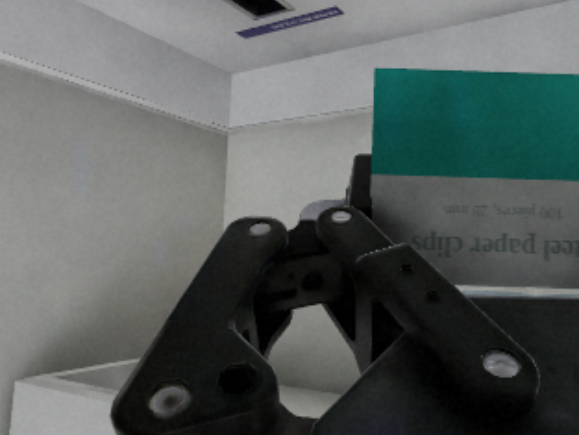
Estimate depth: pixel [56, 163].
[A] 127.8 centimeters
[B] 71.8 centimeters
[B] 71.8 centimeters
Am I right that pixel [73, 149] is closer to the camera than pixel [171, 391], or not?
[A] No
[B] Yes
[A] No
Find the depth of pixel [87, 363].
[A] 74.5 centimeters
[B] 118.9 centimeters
[A] 74.5 centimeters
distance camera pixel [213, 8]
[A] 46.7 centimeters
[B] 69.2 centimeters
[B] 69.2 centimeters
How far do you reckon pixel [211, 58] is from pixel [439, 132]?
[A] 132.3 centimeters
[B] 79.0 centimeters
[B] 79.0 centimeters
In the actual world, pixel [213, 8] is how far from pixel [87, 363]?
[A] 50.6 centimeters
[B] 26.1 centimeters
[A] 50.6 centimeters
